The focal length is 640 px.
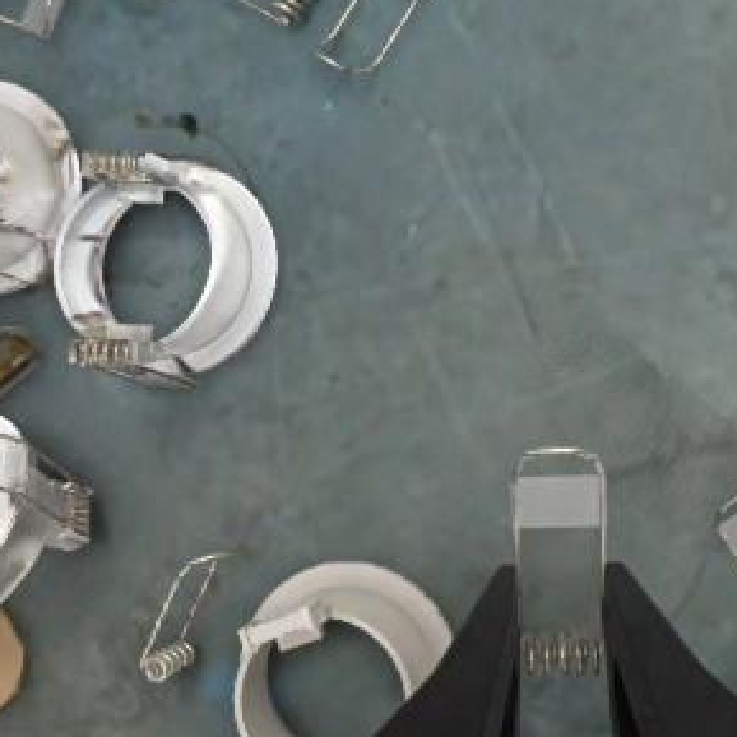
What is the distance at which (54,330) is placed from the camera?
21.9 cm

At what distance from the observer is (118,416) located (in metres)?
0.210

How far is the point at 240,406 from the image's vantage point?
19.7 cm

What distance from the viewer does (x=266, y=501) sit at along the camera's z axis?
0.193m

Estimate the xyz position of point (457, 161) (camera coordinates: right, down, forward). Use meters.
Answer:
(0.027, -0.057, 0.179)

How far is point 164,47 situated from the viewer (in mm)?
211

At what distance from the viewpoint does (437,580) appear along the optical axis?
174mm

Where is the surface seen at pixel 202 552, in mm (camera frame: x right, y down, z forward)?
(-42, 53, 199)

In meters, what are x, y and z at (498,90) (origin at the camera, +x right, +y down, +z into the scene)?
(0.038, -0.076, 0.176)

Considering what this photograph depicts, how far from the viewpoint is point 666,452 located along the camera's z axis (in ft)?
0.506

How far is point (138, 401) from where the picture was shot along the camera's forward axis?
0.208m

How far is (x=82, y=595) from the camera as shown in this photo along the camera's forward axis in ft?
0.692
